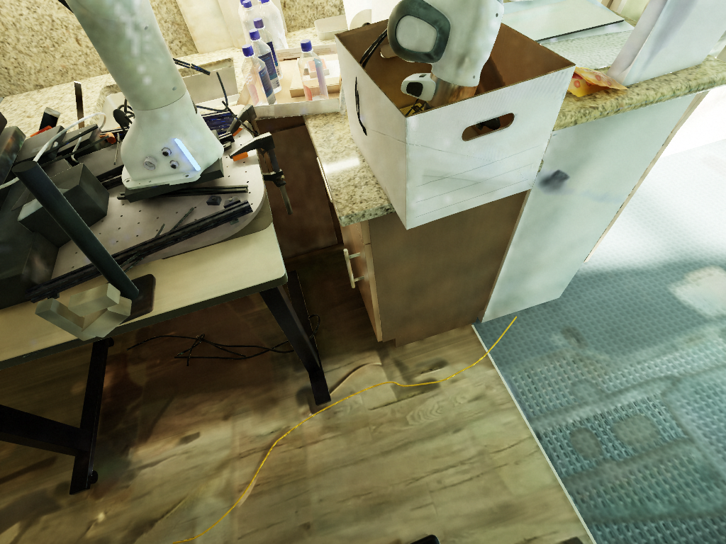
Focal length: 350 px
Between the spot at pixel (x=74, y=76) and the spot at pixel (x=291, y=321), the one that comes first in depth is the spot at pixel (x=291, y=321).
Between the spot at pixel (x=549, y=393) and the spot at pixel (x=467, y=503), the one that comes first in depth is the spot at pixel (x=467, y=503).
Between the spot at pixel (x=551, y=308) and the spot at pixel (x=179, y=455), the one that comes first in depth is the spot at pixel (x=179, y=455).
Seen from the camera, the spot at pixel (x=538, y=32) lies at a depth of 3 feet.
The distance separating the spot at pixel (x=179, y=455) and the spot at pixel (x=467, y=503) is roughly 3 feet.
